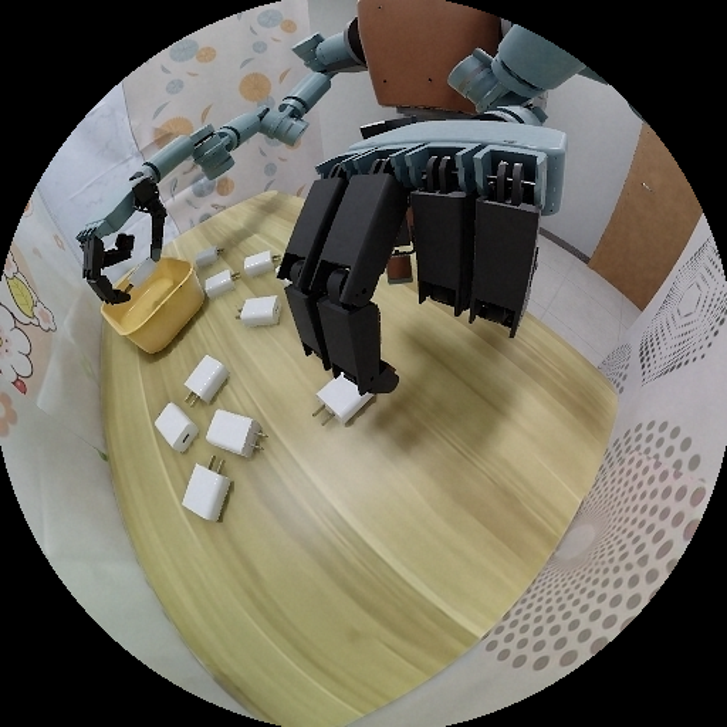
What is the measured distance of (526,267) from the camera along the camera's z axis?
2.68 inches

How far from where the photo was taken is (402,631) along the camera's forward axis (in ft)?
0.426

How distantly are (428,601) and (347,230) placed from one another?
263 millimetres

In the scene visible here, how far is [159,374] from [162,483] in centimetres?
15.8

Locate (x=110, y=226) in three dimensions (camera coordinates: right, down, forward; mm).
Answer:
(-322, -174, 176)

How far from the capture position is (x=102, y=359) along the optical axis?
310mm

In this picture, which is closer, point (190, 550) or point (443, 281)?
point (443, 281)

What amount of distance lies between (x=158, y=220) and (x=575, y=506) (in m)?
0.600

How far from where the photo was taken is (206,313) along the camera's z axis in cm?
34.3

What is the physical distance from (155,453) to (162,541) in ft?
0.346

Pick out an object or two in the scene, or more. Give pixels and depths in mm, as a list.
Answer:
- white plug [205, 482]: 188 mm

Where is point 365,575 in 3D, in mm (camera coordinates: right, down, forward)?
(2, 177, 163)

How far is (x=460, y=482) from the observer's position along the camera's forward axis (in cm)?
20.4

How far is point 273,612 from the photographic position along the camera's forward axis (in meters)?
0.140

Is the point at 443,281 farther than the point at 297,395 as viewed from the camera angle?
No

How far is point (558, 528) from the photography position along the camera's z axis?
0.163 meters

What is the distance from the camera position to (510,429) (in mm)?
227

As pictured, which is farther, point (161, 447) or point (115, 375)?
point (115, 375)
